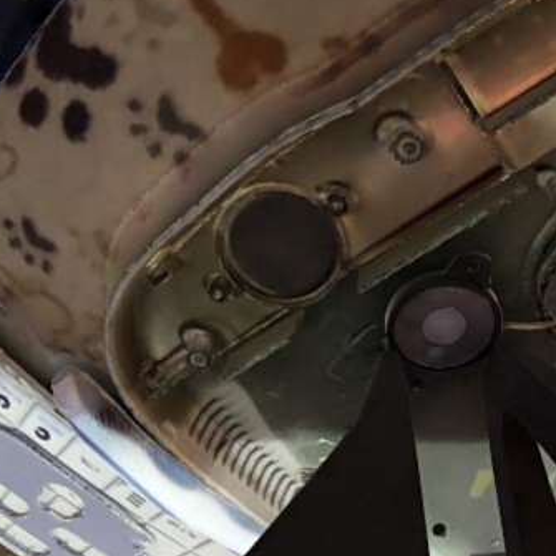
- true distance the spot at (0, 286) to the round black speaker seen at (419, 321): 0.103 m.
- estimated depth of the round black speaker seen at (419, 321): 0.100 m.
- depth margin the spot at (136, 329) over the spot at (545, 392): 0.044 m.
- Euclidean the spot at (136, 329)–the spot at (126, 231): 0.021 m.
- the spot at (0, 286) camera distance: 0.130 m.
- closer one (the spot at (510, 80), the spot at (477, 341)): The spot at (510, 80).
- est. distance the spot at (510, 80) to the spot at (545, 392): 0.047 m.
